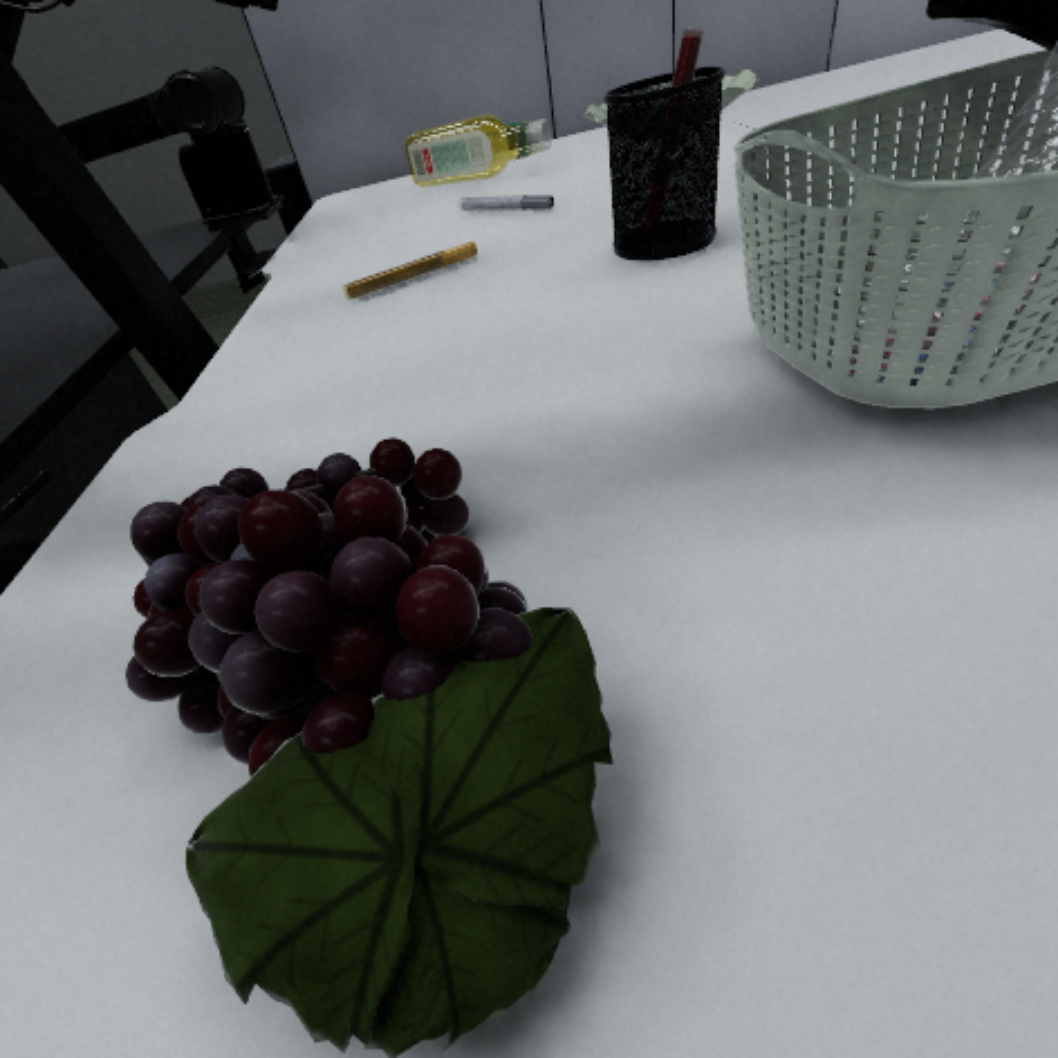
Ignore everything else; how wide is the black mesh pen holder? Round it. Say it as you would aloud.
three inches
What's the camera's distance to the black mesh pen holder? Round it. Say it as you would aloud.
sixteen inches
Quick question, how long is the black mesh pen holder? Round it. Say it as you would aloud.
five inches
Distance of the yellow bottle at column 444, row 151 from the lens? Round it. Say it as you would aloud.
thirty-two inches
